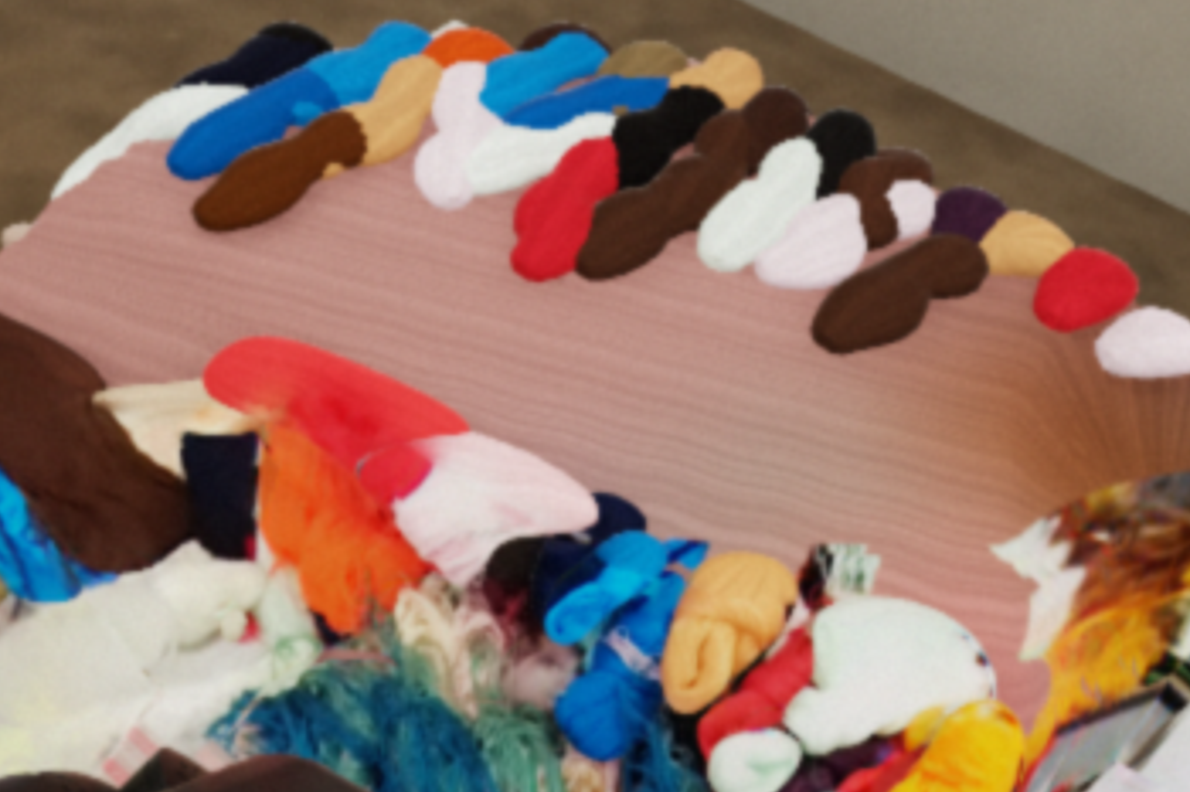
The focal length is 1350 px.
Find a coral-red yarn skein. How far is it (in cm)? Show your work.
Location: (341, 426)
Endpoints: (313, 445), (354, 363)
Size in pixels = sqrt((354 - 313)**2 + (445 - 363)**2) = 92 px
Actual size ~ 8.6 cm
Distance = focal length * actual size / size in pixels = 1350 * 8.6 / 92 = 126.2 cm
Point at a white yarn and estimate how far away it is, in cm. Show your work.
Location: (209, 616)
Endpoints: (139, 669), (266, 574)
Size in pixels = sqrt((266 - 139)**2 + (669 - 574)**2) = 159 px
Actual size ~ 15.3 cm
Distance = focal length * actual size / size in pixels = 1350 * 15.3 / 159 = 129.9 cm
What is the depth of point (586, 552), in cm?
118.8
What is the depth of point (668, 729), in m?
1.138
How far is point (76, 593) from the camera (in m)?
1.308
